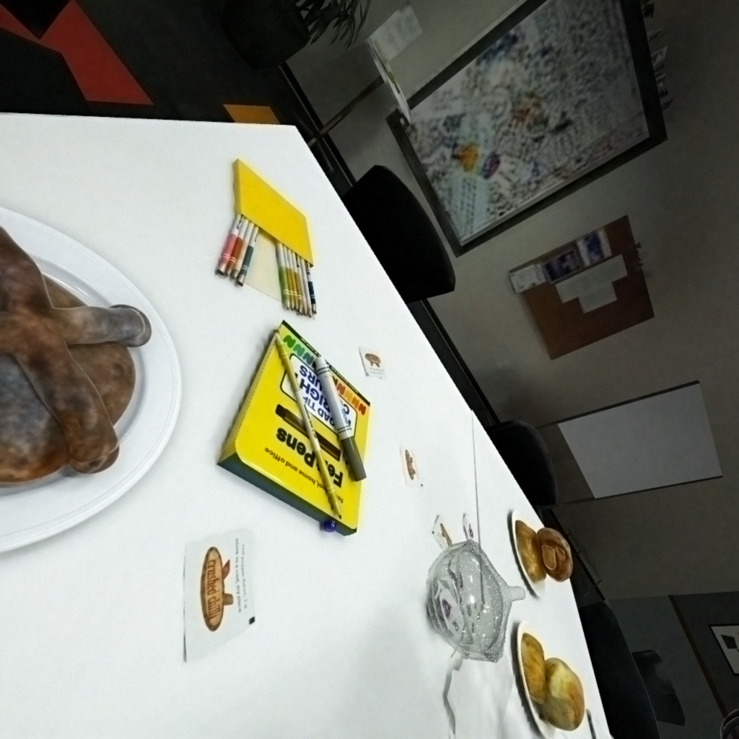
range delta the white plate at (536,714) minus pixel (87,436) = 37.3 cm
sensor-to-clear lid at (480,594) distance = 40.1 cm
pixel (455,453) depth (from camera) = 71.2 cm
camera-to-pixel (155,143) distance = 34.3 cm
